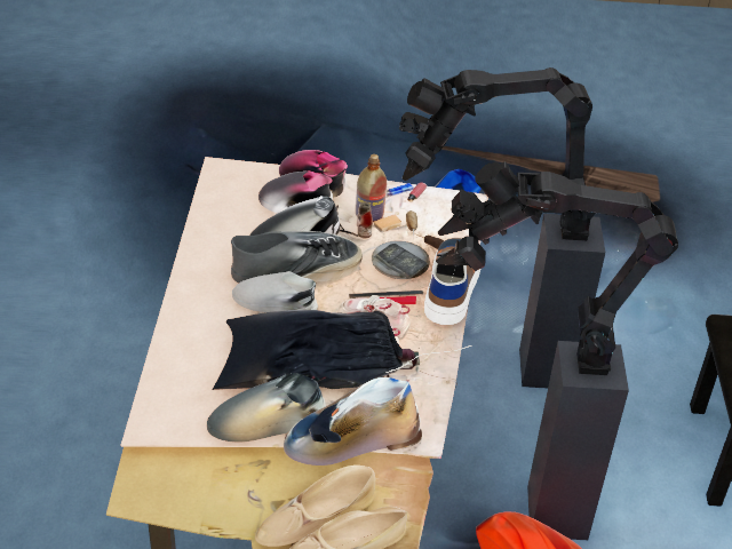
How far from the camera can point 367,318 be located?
2.529 m

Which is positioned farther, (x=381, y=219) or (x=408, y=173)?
(x=381, y=219)

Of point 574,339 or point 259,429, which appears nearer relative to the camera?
point 259,429

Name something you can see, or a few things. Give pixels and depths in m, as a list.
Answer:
- shoe (228,420): 2.345 m
- dark grey sharpening stone (399,254): 2.801 m

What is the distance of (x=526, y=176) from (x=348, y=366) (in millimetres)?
538

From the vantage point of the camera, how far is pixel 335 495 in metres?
2.291

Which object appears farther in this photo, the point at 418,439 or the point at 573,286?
the point at 573,286

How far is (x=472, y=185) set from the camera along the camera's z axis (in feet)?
11.554

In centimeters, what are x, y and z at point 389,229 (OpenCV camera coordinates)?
(5.7, -11.0, 289.9)

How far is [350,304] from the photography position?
2638 mm

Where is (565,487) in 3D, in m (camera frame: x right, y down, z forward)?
(0.459, 0.491, 2.743)

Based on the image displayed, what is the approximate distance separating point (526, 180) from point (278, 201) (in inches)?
31.52

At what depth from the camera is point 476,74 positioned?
2.617 meters

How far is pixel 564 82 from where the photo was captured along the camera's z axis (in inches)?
105.77

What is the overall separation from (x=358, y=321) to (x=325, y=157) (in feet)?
2.049

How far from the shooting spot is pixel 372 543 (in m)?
2.195

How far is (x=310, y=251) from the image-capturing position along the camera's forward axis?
8.867ft

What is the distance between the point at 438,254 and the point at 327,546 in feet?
2.474
